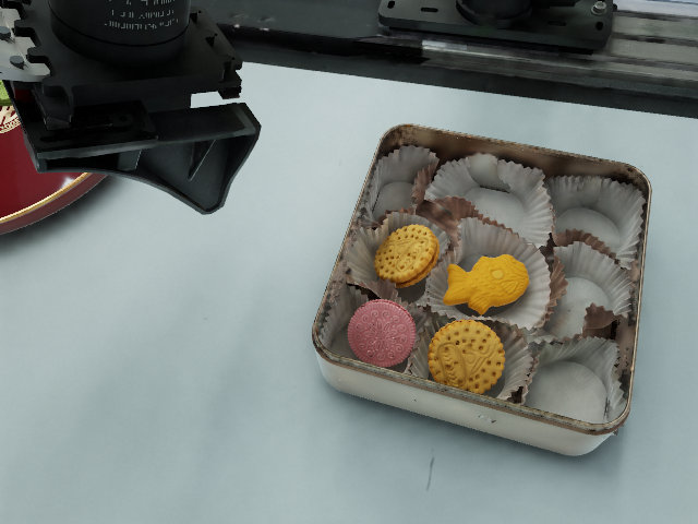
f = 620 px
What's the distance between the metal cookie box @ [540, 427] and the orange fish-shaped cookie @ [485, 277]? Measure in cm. 10.8
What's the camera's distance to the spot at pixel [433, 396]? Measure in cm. 36.2
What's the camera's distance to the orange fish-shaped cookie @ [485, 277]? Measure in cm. 41.9
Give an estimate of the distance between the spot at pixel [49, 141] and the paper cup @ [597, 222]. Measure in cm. 36.9
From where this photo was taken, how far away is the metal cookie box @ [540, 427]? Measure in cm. 35.1
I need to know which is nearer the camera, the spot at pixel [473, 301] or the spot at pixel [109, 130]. spot at pixel [109, 130]
